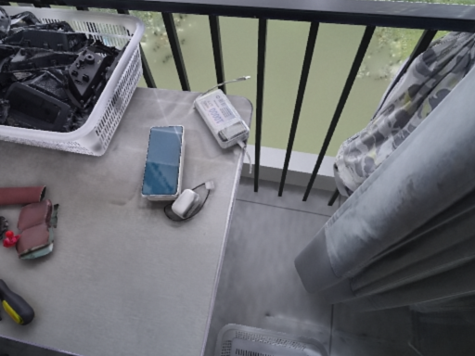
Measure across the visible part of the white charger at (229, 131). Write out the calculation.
Real span ≈ 7.4 cm
Opposite edges: (217, 139), (244, 122)
Span in pixels = √((244 - 217)² + (139 - 122)²) = 32 px
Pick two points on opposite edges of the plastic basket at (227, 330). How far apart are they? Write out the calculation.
Real span ≈ 36.3 cm
Opposite edges: (215, 351), (327, 351)
Span in pixels = 327 - 215 = 112 px
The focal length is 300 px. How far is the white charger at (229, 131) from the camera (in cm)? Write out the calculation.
Depth = focal length × real span / span in pixels = 300 × 7.4 / 32 = 69.4 cm
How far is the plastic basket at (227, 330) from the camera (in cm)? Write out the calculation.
Depth = focal length × real span / span in pixels = 300 × 36.3 / 112 = 97.2 cm
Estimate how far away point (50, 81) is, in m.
0.690
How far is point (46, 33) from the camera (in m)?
0.672
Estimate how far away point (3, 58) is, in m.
0.687
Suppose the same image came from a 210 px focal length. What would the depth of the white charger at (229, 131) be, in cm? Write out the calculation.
Depth = focal length × real span / span in pixels = 210 × 7.4 / 32 = 48.6 cm
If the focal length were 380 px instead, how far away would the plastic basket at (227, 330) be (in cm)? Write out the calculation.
Depth = focal length × real span / span in pixels = 380 × 36.3 / 112 = 123.2 cm
